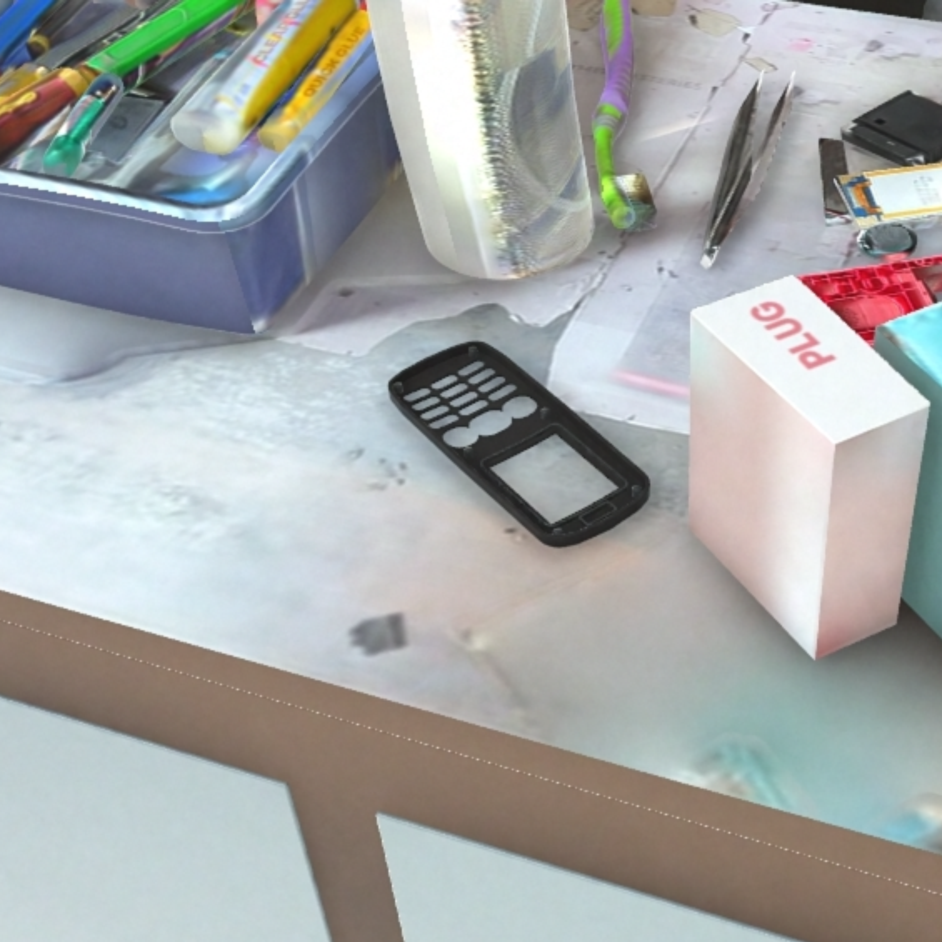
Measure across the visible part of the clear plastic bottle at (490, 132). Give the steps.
Physical size ≈ 6.9 cm
Endpoints: (398, 145), (578, 121)
Apparent size = √((578 − 398)² + (145 − 121)²) = 182 px
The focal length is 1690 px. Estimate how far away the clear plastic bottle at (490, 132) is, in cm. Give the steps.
Depth = focal length × physical size / apparent size = 1690 × 6.9 / 182 = 64.1 cm
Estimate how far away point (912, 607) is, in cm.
53.9
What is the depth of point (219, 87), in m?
0.711
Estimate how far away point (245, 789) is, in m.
0.605
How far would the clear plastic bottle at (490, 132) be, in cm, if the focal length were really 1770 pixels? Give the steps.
Depth = focal length × physical size / apparent size = 1770 × 6.9 / 182 = 67.1 cm
